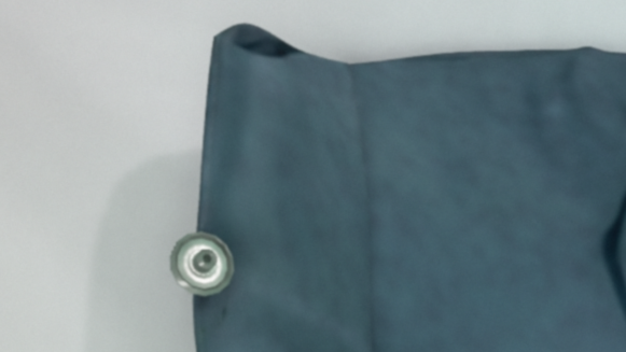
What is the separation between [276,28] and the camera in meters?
0.232

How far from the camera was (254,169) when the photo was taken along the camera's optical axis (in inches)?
5.80

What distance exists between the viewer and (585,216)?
0.230 meters

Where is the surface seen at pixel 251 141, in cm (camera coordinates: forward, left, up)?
(14.7, 2.2, 1.0)

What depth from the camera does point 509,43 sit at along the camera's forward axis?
10.45 inches

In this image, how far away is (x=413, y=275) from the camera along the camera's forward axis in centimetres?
19.9

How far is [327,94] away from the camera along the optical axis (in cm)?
18.9

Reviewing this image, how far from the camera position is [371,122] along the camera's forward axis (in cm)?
21.0

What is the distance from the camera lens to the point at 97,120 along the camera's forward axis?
0.198m

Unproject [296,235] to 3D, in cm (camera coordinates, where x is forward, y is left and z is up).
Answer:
(15.9, 0.7, -2.2)

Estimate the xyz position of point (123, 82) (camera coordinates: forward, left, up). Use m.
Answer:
(0.205, 0.090, 0.042)

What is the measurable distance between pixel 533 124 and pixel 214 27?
0.533 ft

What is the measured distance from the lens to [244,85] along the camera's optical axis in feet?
0.489

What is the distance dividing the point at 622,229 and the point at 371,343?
0.132 meters

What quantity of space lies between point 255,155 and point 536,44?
193 mm
